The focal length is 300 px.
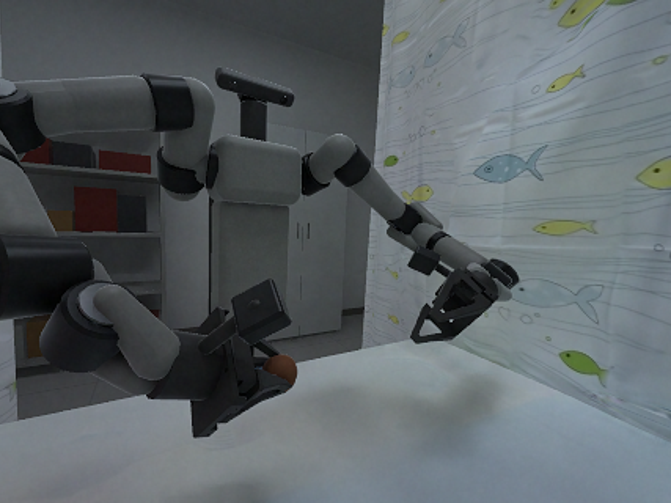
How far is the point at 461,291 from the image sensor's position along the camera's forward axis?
1.471ft

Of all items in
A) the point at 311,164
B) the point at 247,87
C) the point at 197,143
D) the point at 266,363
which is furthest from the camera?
the point at 311,164

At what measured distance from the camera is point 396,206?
78.6cm

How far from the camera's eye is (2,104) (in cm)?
31.0

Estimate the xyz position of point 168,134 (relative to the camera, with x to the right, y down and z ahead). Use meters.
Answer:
(-0.303, -0.213, 0.524)

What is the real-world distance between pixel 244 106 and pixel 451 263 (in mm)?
571

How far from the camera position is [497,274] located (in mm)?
550

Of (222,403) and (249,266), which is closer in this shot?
(222,403)

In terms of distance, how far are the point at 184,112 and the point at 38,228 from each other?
327 millimetres

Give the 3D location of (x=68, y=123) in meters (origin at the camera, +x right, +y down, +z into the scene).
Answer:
(-0.364, -0.175, 0.382)

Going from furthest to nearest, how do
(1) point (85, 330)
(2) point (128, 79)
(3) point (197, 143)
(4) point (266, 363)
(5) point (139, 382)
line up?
(3) point (197, 143)
(2) point (128, 79)
(4) point (266, 363)
(5) point (139, 382)
(1) point (85, 330)

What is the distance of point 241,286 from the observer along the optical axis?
0.65m

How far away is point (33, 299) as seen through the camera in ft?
0.66

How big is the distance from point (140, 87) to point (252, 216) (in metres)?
0.30

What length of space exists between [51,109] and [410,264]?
570 millimetres

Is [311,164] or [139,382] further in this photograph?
[311,164]

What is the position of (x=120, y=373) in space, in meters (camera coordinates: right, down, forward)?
(-0.171, 0.096, 0.226)

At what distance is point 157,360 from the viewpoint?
0.729 ft

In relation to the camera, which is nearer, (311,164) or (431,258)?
(431,258)

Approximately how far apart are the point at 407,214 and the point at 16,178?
720mm

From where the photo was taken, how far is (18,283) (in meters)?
0.19

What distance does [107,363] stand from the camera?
8.92 inches

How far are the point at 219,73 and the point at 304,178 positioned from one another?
27.3 centimetres
